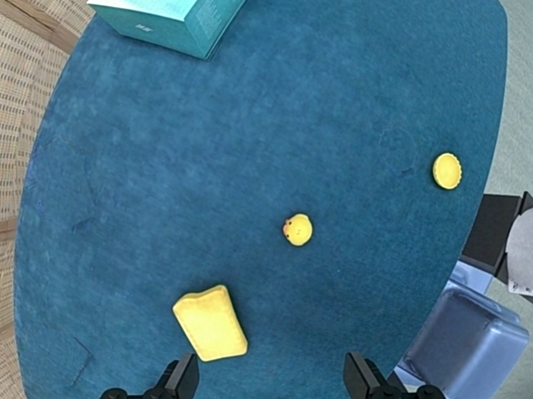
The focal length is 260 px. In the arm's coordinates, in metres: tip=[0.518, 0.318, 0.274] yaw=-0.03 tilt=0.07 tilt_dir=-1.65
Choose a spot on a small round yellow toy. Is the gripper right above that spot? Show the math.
Small round yellow toy: at (296, 234)
Spot straight below the gripper: (269, 267)
Offset right in the image ≈ 0.031 m
Offset up in the image ≈ 0.049 m
Image right, in the arm's axes = (cos(yaw), sin(yaw)) = (cos(-0.03), sin(-0.03)) = (1.000, -0.030)
Image up, in the arm's axes = (-sin(yaw), cos(yaw)) = (0.030, 1.000)
Move = offset right × image right + offset up × image up = 0.031 × (1.000, -0.030) + 0.049 × (0.030, 1.000) = (0.032, 0.048) m
Goal = tip + move = (0.518, 0.318) + (0.032, 0.048) = (0.550, 0.366) m
Length of the move = √(0.032² + 0.048²) = 0.058 m
Lined up (within 0.02 m)? 0.058 ≥ 0.02, so no
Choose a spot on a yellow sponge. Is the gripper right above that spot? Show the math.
Yellow sponge: at (222, 339)
Spot straight below the gripper: (269, 267)
Offset right in the image ≈ -0.061 m
Offset up in the image ≈ -0.094 m
Image right, in the arm's axes = (cos(yaw), sin(yaw)) = (cos(-0.03), sin(-0.03)) = (1.000, -0.030)
Image up, in the arm's axes = (-sin(yaw), cos(yaw)) = (0.030, 1.000)
Move = offset right × image right + offset up × image up = -0.061 × (1.000, -0.030) + (-0.094) × (0.030, 1.000) = (-0.064, -0.092) m
Goal = tip + move = (0.518, 0.318) + (-0.064, -0.092) = (0.454, 0.226) m
Length of the move = √((-0.064)² + (-0.092)²) = 0.112 m
Lined up (within 0.02 m)? 0.112 ≥ 0.02, so no
